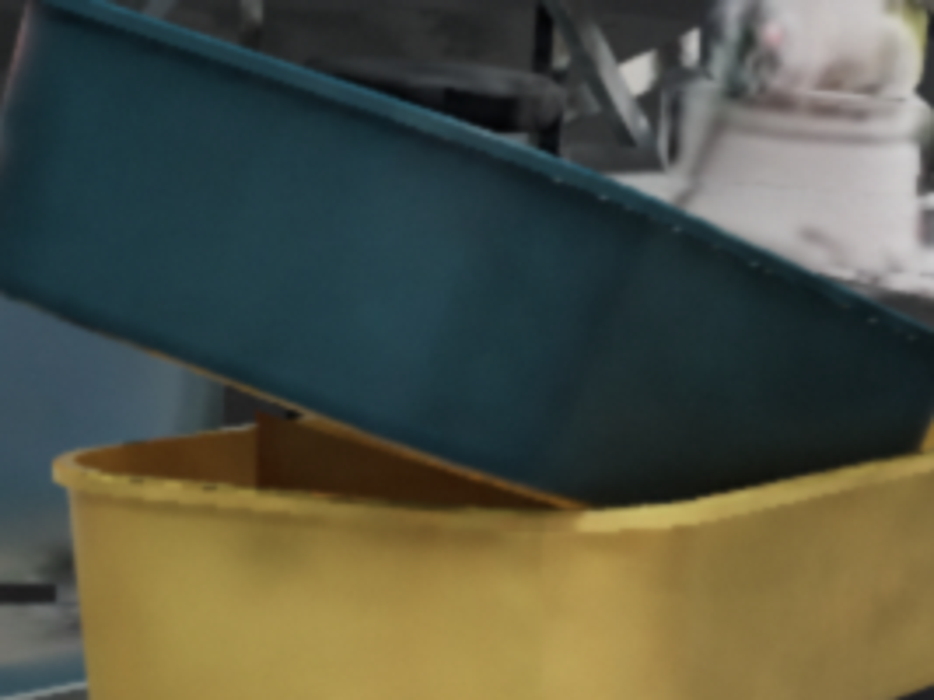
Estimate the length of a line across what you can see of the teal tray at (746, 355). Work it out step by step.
True span ≈ 6.3 cm
Opposite edges: (401, 447), (512, 140)
Span in the image = √((512 - 401)² + (447 - 140)²) = 326 px
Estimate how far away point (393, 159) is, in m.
0.642
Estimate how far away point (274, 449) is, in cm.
77.5
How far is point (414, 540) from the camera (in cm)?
68.8
